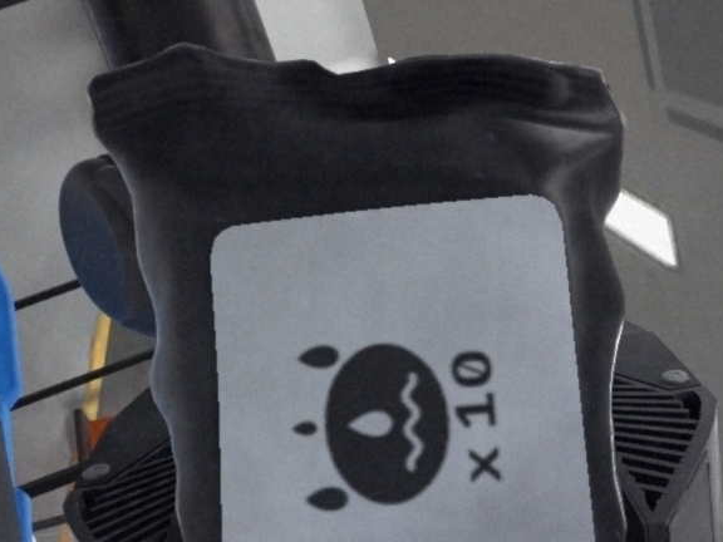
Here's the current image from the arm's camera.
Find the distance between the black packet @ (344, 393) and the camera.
It's 0.138 metres away.
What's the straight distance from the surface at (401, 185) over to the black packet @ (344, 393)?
Straight line: 0.032 metres.
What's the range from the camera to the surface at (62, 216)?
It's 0.414 metres away.
